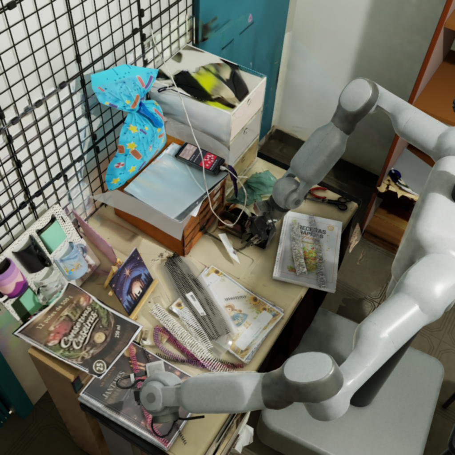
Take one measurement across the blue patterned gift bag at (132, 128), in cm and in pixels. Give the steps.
Real span ~ 35.2 cm
Edges: (123, 64), (138, 171)
Span in pixels = sqrt((138 - 123)**2 + (171 - 64)**2) = 108 px
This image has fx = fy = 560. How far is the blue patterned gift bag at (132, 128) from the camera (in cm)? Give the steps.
Depth = focal length * real span / span in pixels = 560 * 35.2 / 108 = 182.5 cm
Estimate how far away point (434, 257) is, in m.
1.18
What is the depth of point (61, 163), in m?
1.72
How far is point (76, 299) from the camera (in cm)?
167.3
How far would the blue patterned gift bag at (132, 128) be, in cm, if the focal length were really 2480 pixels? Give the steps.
Depth = focal length * real span / span in pixels = 2480 * 35.2 / 108 = 808.3 cm
